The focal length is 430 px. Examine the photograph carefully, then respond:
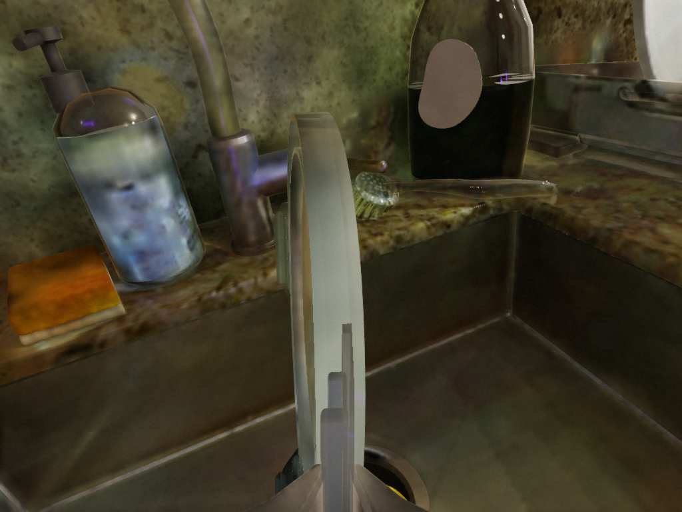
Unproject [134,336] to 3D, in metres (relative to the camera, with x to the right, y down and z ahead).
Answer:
(-0.166, 0.065, 0.349)

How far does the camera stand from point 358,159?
377mm

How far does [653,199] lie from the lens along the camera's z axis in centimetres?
39.2

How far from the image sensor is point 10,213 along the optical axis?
406 mm

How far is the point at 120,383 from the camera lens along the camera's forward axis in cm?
35.6

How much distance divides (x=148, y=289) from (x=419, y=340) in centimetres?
27.6

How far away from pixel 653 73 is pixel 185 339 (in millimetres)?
461

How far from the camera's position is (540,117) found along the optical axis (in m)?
0.49

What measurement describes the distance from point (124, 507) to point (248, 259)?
0.766ft

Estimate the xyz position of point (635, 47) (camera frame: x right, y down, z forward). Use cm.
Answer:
(43.5, -30.7, 63.8)

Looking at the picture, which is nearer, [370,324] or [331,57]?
[370,324]

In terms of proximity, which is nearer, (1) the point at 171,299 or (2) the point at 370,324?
(1) the point at 171,299

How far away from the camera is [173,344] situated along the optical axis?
0.36m

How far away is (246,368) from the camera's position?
15.63 inches

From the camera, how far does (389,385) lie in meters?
0.44

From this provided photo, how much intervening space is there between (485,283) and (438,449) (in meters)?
0.18

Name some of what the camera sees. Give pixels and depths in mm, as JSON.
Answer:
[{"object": "dish brush", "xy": [385, 193], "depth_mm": 431}, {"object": "tap lever", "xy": [380, 164], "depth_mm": 363}, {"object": "blue soap bottle", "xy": [140, 219], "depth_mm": 346}, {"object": "orange sponge", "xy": [57, 282], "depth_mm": 347}, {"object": "round lid", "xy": [338, 420], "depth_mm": 76}]

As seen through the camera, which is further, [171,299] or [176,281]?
[176,281]
